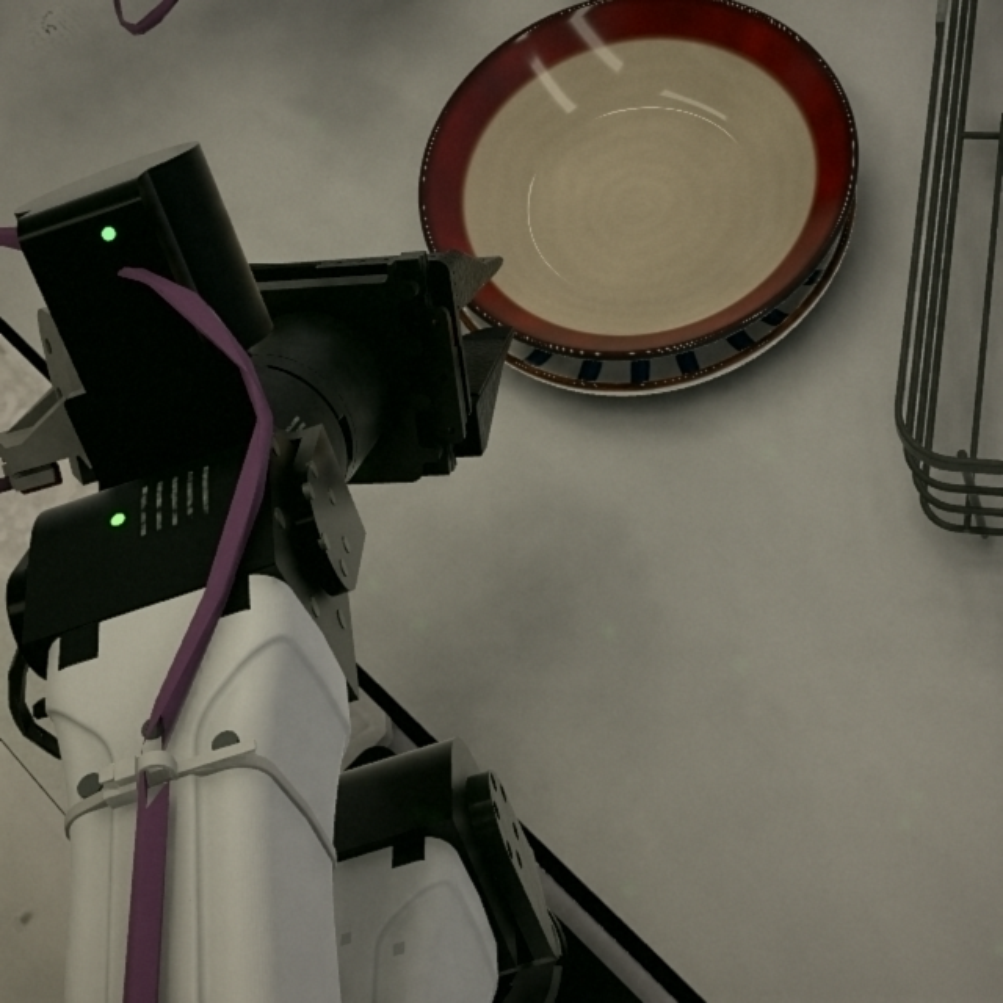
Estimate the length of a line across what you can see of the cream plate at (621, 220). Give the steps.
True span ≈ 20.2 cm
Edges: (418, 181), (857, 181)
Span in the image = 857 - 418 = 439 px
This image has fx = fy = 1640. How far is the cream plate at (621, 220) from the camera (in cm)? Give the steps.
Depth = focal length · true span / span in the image = 1640 · 20.2 / 439 = 75.5 cm
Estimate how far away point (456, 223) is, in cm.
77.0
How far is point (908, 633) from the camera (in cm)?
67.6
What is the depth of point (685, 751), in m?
0.676
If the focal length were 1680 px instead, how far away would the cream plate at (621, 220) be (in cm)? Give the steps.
Depth = focal length · true span / span in the image = 1680 · 20.2 / 439 = 77.3 cm
